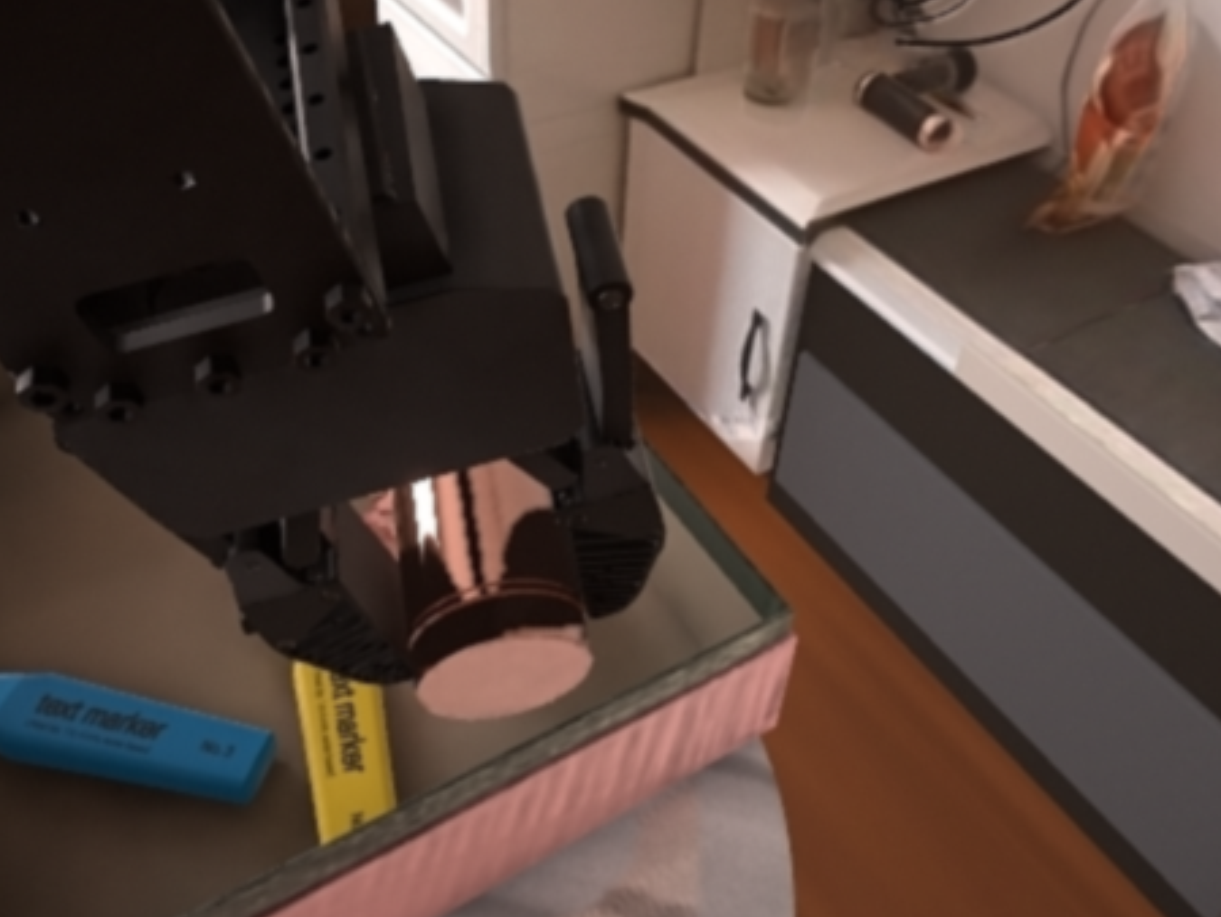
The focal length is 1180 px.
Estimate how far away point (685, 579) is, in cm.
41.7
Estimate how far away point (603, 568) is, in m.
0.283
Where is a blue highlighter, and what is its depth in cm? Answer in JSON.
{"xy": [28, 725], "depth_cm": 35.6}
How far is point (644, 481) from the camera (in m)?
0.259
